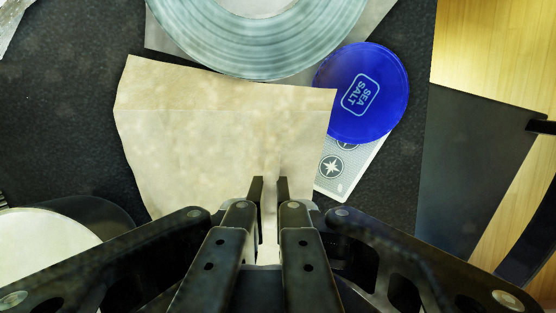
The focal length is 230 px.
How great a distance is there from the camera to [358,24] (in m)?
0.193

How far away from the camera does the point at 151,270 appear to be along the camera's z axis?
7.6cm

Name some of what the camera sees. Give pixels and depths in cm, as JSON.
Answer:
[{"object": "blue round lid", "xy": [380, 101], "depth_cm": 20.3}]

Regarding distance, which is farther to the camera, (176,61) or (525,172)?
(525,172)

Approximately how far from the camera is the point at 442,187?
1.752 ft

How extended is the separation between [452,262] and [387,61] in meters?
0.179

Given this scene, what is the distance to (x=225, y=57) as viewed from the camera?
0.154 m

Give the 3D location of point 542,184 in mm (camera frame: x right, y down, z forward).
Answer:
(1190, 126, 1038)

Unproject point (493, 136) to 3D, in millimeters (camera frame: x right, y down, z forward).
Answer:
(469, -43, 502)

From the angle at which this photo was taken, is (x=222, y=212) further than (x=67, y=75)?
No

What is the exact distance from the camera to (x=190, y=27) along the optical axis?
14.9cm

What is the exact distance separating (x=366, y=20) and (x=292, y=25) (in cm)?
8.2

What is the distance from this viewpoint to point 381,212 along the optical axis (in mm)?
241

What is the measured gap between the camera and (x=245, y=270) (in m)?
0.064

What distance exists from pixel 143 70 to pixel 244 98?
0.098m

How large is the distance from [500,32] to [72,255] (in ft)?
4.431

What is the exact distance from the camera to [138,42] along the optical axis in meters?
0.196

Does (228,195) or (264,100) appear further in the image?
(228,195)
